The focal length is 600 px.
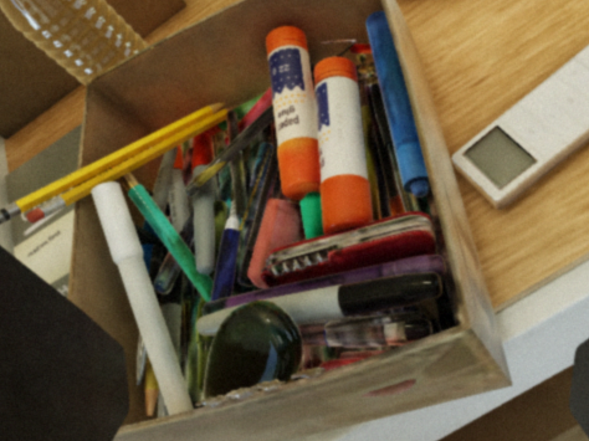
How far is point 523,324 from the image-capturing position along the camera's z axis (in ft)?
1.035

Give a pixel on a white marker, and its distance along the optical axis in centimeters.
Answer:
(153,336), 31.8 centimeters

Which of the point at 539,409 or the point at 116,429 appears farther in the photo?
the point at 539,409

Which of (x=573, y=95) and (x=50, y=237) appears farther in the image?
(x=50, y=237)

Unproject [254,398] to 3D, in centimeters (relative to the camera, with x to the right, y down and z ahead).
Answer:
(-1.6, 7.3, 24.4)

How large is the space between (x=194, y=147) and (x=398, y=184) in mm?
155

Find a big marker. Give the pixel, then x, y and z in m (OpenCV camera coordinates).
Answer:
(356, 302), at (0.029, 0.038, 0.275)

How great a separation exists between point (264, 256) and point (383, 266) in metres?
0.073

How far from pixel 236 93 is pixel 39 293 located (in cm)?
35.7

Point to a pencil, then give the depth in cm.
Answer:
(143,143), 36.9 cm

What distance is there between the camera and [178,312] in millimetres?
349

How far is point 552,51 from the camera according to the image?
1.205 feet

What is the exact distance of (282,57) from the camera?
0.355 m

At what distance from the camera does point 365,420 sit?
32.0 cm

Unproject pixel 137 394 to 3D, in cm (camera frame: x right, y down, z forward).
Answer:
(-8.7, 9.6, 33.4)

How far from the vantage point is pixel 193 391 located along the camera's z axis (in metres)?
0.340

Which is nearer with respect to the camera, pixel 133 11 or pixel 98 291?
pixel 98 291

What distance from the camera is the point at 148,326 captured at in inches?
12.56

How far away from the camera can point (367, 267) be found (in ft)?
0.970

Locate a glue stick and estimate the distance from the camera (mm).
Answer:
(296, 107), 342 mm

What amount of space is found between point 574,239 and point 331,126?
0.477 ft

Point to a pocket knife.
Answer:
(384,245)
